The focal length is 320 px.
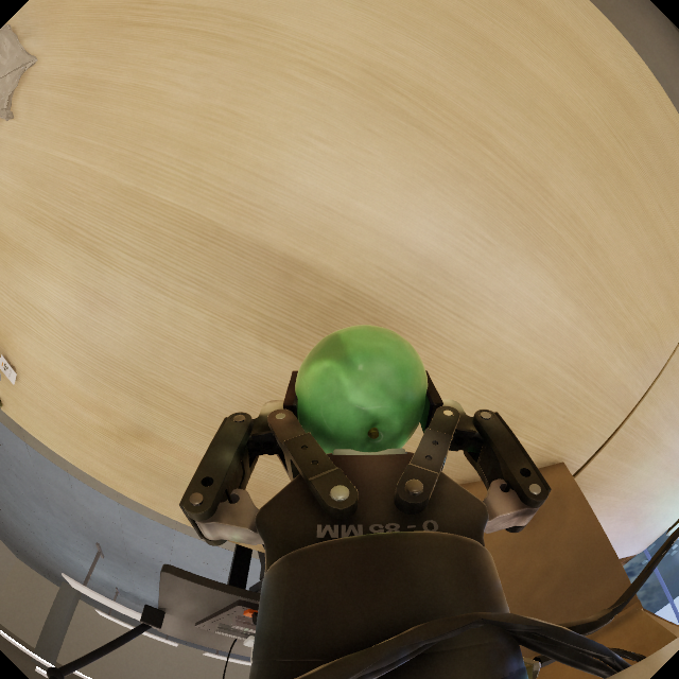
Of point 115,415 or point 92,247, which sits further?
point 115,415

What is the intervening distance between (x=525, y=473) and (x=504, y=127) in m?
0.255

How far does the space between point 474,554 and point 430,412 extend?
0.094 m

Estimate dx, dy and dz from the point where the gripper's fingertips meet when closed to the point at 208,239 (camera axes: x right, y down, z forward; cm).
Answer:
(-12.2, -10.7, 4.4)

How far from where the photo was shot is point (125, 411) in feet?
1.059

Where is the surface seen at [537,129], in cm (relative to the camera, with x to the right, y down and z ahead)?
(17.1, -18.1, 19.4)

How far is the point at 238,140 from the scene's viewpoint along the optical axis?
0.673ft

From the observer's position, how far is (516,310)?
0.883ft

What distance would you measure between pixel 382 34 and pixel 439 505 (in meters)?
0.305

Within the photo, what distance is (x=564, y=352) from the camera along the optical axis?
29.1 cm

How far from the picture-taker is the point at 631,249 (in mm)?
235

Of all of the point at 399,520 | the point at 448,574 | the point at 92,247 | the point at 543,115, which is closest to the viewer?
the point at 448,574

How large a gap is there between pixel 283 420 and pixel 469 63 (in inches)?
11.60

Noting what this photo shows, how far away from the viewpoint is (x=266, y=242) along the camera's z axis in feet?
0.797

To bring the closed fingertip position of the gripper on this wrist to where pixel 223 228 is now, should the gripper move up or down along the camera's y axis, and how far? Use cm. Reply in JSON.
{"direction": "up", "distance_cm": 11.4}

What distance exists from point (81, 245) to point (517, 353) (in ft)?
1.501

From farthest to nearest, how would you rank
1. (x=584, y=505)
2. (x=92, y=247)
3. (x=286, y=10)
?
(x=584, y=505) → (x=92, y=247) → (x=286, y=10)

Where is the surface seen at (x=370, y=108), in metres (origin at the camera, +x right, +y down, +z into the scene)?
(0.024, -0.175, 0.196)

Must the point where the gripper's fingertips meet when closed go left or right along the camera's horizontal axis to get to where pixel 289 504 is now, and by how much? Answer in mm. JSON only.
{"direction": "left", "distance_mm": 30}

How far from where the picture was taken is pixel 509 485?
10.7 centimetres

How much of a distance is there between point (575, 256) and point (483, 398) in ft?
0.585

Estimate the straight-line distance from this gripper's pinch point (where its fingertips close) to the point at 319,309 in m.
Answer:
0.092

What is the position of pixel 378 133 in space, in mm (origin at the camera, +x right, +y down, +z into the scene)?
(29, -157, 205)

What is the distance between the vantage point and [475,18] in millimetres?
150

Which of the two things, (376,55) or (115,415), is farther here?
(115,415)

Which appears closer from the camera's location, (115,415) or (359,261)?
(359,261)

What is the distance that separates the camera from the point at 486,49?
16.4 cm
